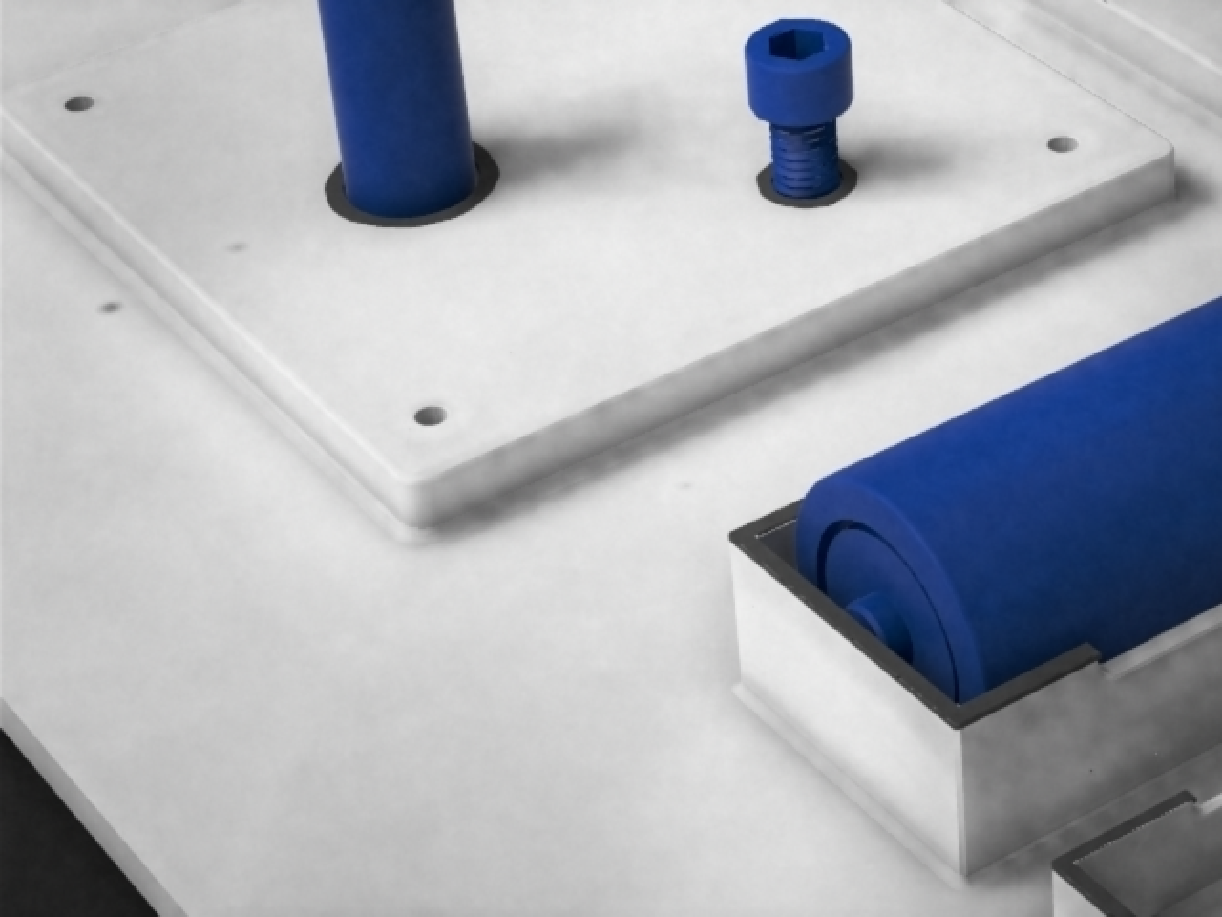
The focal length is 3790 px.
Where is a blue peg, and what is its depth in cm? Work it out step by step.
Position in the image: (375, 115)
Endpoints: (334, 113), (465, 96)
Apparent size = sqrt((465 - 334)^2 + (113 - 96)^2) = 132 px
True size: about 1.6 cm
Depth = focal length * true size / apparent size = 3790 * 1.6 / 132 = 45.9 cm
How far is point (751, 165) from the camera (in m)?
0.467
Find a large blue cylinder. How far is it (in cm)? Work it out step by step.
Position in the image: (995, 560)
Endpoints: (1055, 371), (1172, 628)
Apparent size = sqrt((1172 - 1055)^2 + (628 - 371)^2) = 282 px
True size: about 2.9 cm
Depth = focal length * true size / apparent size = 3790 * 2.9 / 282 = 39.0 cm
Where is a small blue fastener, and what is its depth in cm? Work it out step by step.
Position in the image: (808, 67)
Endpoints: (799, 19), (799, 198)
Apparent size = 198 - 19 = 179 px
True size: about 2.2 cm
Depth = focal length * true size / apparent size = 3790 * 2.2 / 179 = 46.6 cm
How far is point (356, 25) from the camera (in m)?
0.448
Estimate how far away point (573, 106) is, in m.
0.481
